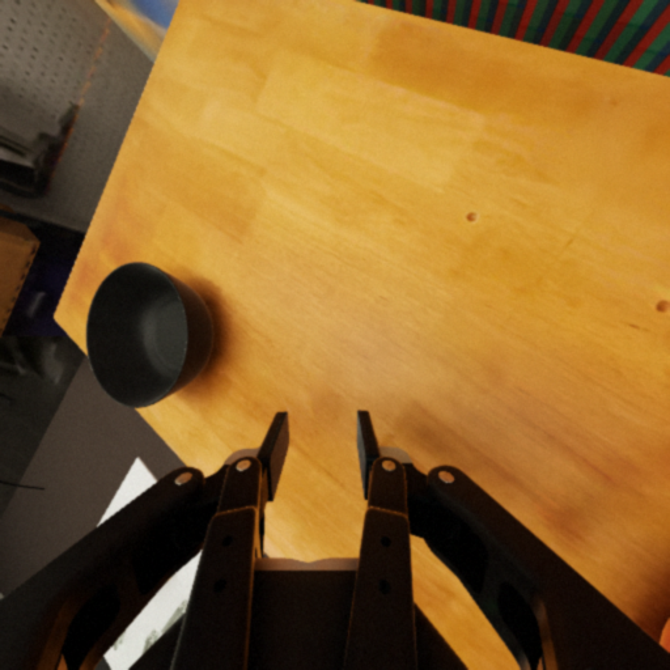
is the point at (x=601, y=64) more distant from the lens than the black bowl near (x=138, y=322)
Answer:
No.
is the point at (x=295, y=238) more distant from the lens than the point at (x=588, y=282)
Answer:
Yes.
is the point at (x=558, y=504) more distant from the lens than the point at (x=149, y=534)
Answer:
Yes.
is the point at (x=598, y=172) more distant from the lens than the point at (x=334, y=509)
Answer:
No.
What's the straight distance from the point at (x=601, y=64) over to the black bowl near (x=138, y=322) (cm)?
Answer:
56.1 centimetres.
